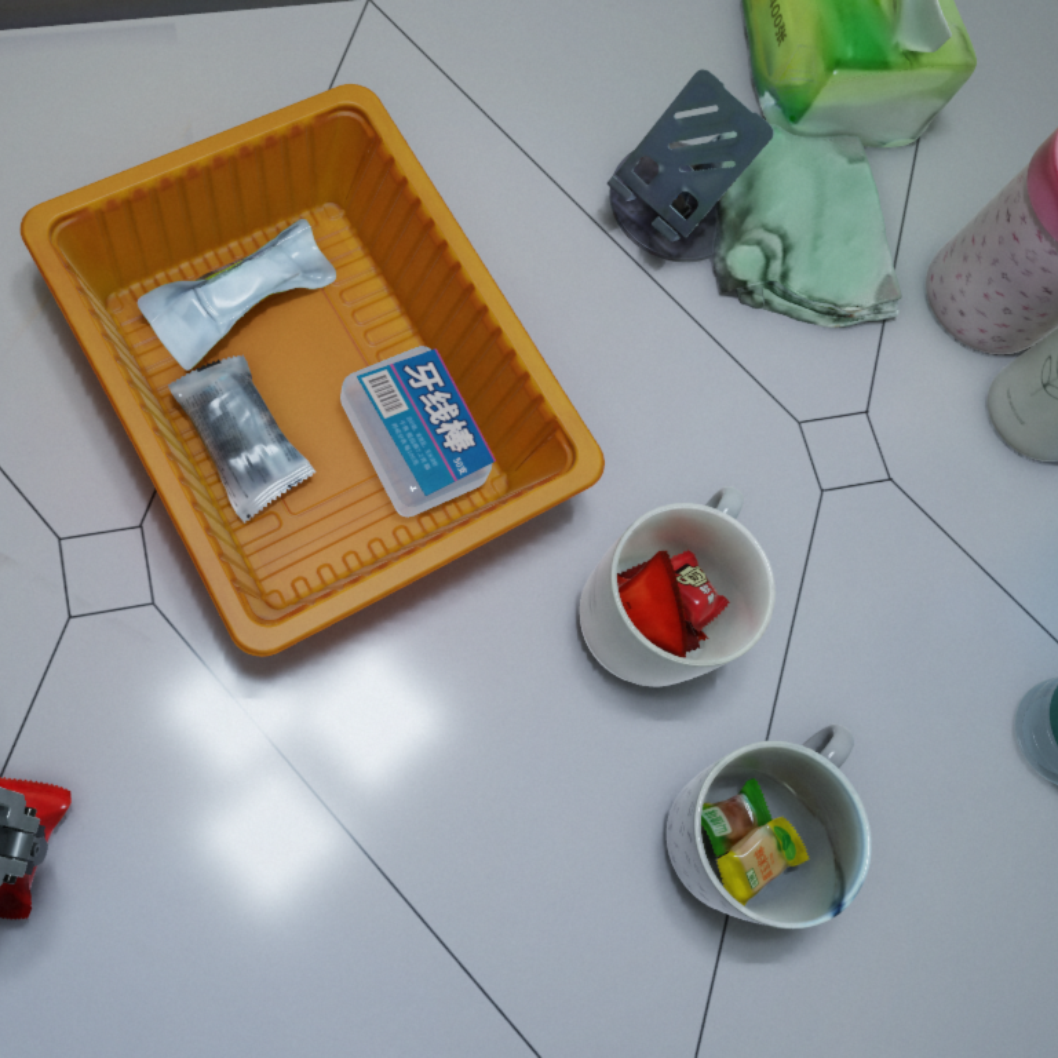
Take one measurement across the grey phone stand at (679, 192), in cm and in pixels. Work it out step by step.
True span ≈ 9.9 cm
Edge pixels: (636, 244), (749, 110)
Span in pixels = √((749 − 636)² + (244 − 110)²) = 175 px
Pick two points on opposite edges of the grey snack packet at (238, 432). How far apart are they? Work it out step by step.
True span ≈ 8.3 cm
Edge pixels: (198, 368), (277, 495)
Span in pixels = √((277 − 198)² + (495 − 368)²) = 150 px
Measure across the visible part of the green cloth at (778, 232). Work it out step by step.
True span ≈ 10.5 cm
Edge pixels: (713, 248), (881, 209)
Span in pixels = √((881 − 713)² + (248 − 209)²) = 172 px
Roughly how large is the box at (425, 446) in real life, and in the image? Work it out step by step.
True span ≈ 8.2 cm
Edge pixels: (382, 361), (452, 498)
Span in pixels = √((452 − 382)² + (498 − 361)²) = 154 px
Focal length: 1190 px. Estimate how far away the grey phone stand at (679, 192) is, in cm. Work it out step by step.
Depth = focal length × true span / span in pixels = 1190 × 9.9 / 175 = 67.3 cm
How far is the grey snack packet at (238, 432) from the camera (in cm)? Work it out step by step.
Depth = focal length × true span / span in pixels = 1190 × 8.3 / 150 = 65.8 cm
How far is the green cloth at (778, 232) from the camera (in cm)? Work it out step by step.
Depth = focal length × true span / span in pixels = 1190 × 10.5 / 172 = 72.6 cm
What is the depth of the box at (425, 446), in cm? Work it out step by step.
Depth = focal length × true span / span in pixels = 1190 × 8.2 / 154 = 63.4 cm
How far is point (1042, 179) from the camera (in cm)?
60.7
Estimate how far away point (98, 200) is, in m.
0.608
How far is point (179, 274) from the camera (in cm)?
66.8
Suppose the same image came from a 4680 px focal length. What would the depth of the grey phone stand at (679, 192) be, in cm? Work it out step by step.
Depth = focal length × true span / span in pixels = 4680 × 9.9 / 175 = 264.8 cm
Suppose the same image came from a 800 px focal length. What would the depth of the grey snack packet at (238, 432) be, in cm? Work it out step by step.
Depth = focal length × true span / span in pixels = 800 × 8.3 / 150 = 44.3 cm
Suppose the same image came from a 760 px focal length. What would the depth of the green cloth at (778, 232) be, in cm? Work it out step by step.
Depth = focal length × true span / span in pixels = 760 × 10.5 / 172 = 46.4 cm
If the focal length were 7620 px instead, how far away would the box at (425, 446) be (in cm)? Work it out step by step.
Depth = focal length × true span / span in pixels = 7620 × 8.2 / 154 = 405.7 cm
